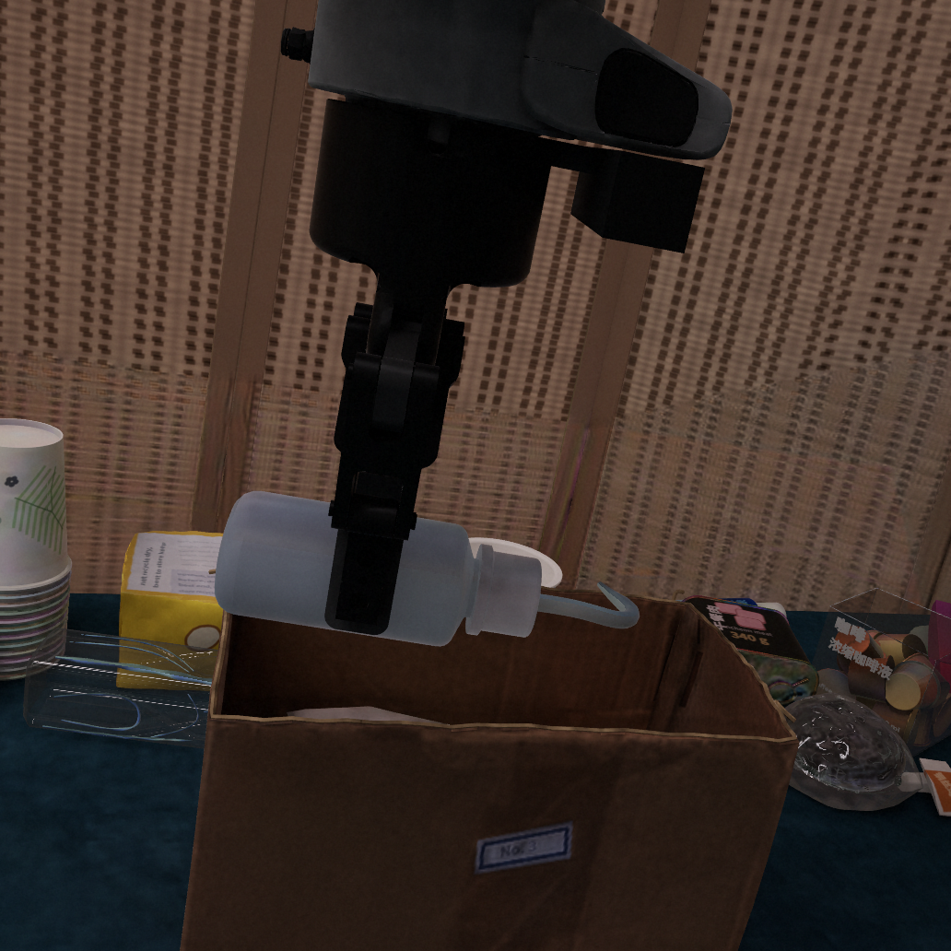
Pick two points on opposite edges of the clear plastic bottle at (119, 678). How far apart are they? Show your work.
Real span ≈ 5.6 cm
Opposite edges: (111, 737), (125, 636)
Apparent span = √((125 - 111)² + (737 - 636)²) = 102 px
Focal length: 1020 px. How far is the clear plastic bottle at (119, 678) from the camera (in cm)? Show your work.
Distance = focal length · real span / apparent span = 1020 · 5.6 / 102 = 56.0 cm
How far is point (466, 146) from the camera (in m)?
0.30
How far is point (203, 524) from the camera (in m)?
1.38
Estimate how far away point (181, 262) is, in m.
1.26
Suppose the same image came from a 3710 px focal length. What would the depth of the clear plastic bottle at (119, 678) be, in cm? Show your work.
Distance = focal length · real span / apparent span = 3710 · 5.6 / 102 = 203.7 cm
